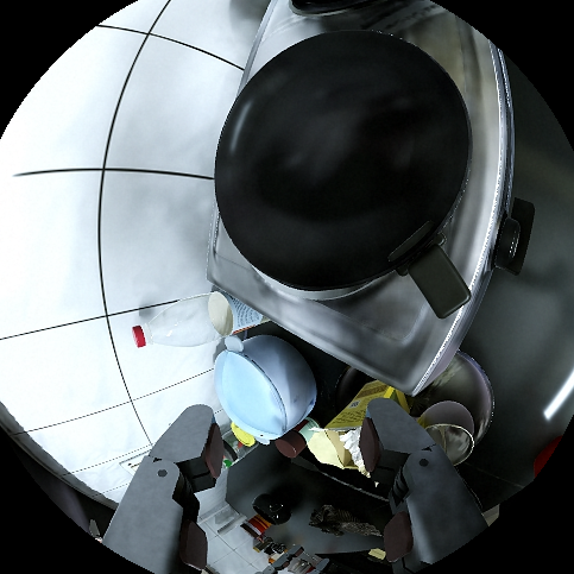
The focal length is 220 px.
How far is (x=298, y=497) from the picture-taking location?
0.53 m

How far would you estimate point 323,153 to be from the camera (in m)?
0.13

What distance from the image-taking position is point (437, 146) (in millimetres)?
84

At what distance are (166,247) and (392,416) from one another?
327mm

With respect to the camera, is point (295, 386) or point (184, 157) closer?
point (184, 157)

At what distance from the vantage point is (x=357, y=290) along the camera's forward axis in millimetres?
174

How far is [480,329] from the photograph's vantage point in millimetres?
207

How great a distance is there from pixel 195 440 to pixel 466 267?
19.9cm

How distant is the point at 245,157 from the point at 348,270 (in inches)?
5.65

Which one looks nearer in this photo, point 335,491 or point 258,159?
point 258,159

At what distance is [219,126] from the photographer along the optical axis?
255 millimetres

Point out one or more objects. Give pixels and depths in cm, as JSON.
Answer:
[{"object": "black pan", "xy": [316, 168], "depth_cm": 13.6}, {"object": "clear bottle", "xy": [215, 307], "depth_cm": 30.4}, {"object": "light blue pot", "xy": [296, 395], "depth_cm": 34.3}]

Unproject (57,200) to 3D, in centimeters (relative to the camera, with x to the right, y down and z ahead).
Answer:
(-26.1, -9.7, 13.5)

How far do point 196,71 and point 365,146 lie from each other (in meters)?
0.28

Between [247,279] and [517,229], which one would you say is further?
[247,279]

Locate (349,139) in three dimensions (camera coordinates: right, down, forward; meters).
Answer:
(0.042, -0.096, 0.117)

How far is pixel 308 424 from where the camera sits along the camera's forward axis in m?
0.39

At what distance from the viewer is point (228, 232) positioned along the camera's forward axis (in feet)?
0.57
